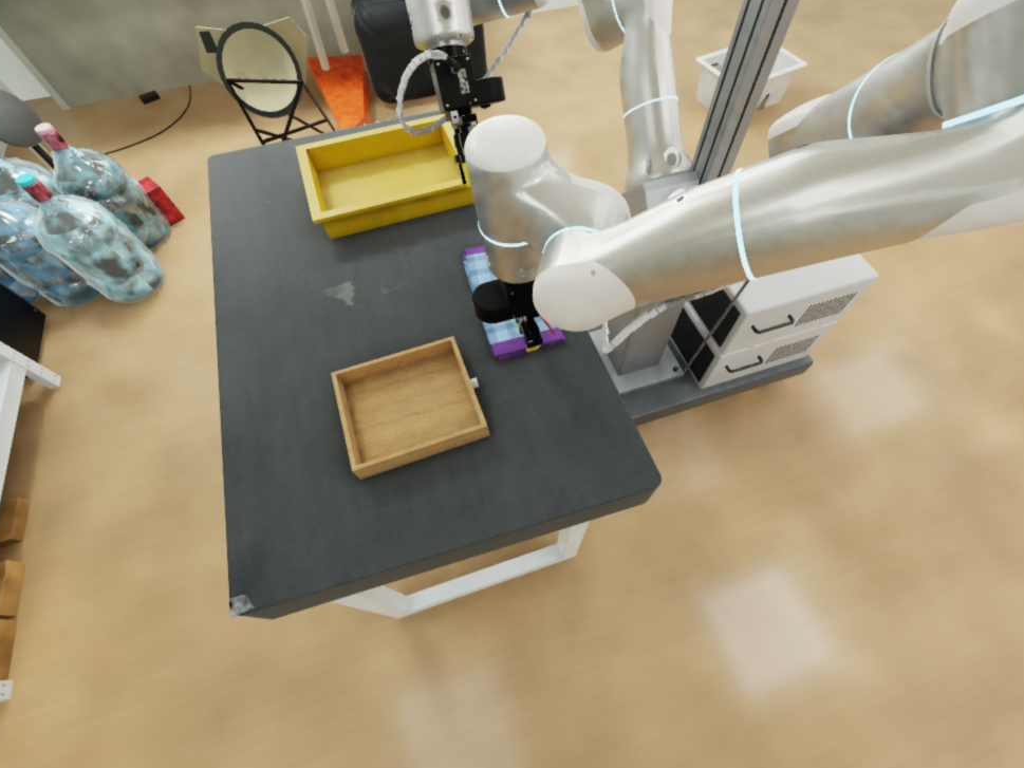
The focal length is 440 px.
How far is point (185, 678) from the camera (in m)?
1.301
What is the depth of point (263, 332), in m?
0.905
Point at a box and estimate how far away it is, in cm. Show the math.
Pixel: (434, 398)
Edges: (342, 427), (478, 386)
Apparent size = √((478 - 342)² + (427 - 386)²) = 142 px
Real size ≈ 24.8 cm
Depth = focal length · real size / apparent size = 440 · 24.8 / 142 = 76.8 cm
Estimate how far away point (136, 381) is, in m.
1.763
